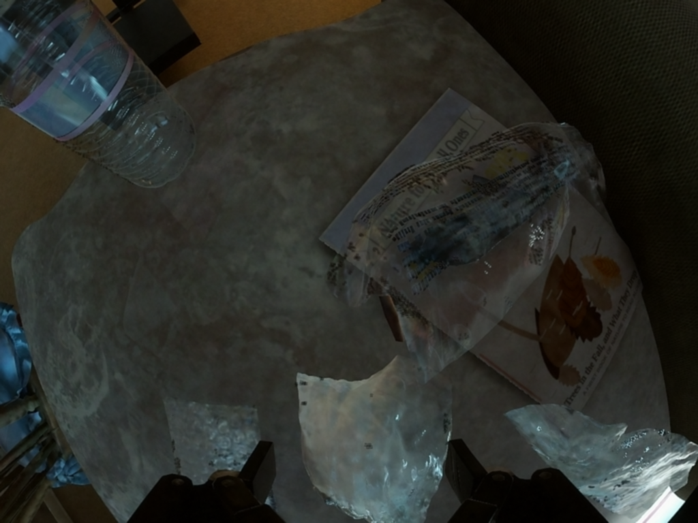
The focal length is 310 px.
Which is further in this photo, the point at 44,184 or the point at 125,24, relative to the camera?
the point at 44,184

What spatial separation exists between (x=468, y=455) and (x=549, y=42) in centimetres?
26.4

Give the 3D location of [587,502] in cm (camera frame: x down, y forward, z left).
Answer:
(7.9, 5.6, -7.8)

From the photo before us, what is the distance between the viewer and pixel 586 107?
0.16 m

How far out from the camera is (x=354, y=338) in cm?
18.5

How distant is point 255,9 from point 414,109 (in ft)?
3.64

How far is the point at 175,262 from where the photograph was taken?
0.629 feet

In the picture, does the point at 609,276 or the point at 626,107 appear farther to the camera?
the point at 609,276

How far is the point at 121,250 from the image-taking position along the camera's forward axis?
0.635ft

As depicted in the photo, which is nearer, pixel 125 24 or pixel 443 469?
pixel 443 469

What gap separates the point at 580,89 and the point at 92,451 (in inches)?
19.68

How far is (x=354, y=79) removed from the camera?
20.4 centimetres

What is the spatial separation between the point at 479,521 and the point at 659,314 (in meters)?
0.25

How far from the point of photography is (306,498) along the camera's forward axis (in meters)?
0.17

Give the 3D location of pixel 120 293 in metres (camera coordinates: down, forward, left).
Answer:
(0.025, 0.190, 0.173)

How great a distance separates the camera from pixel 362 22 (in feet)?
0.69

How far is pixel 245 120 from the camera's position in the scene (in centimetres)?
20.2
